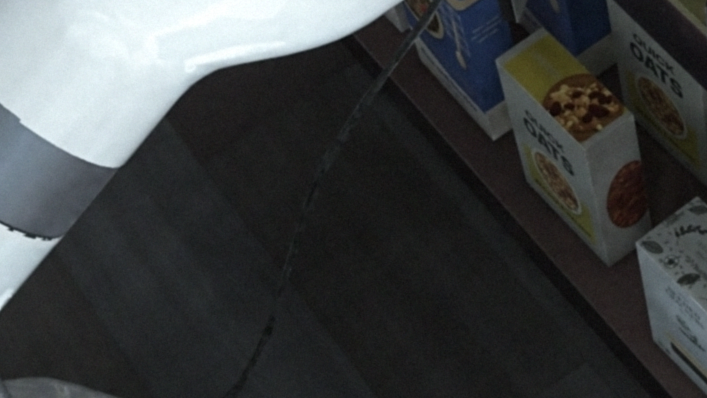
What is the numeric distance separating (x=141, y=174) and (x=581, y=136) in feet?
2.012

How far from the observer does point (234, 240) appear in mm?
1963

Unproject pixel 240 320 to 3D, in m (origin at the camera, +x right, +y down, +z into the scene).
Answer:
(-0.115, 0.123, 1.908)

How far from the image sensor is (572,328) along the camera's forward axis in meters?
1.821

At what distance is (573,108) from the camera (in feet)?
5.278

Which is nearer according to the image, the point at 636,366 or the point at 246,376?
the point at 246,376

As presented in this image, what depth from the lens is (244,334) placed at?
74.74 inches

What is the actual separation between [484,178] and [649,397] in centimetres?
26.4

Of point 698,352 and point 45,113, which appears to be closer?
point 45,113

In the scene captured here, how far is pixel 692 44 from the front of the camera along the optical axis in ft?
3.642

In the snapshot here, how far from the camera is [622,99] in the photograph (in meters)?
1.846

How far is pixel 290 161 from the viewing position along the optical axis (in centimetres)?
200.1

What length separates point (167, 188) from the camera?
201.8 centimetres

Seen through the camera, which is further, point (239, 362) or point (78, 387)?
point (239, 362)

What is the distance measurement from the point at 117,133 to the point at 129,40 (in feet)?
0.125

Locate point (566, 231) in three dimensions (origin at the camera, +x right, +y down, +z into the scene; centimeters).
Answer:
(20.2, 3.1, 177.9)

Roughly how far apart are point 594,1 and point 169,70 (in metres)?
1.209
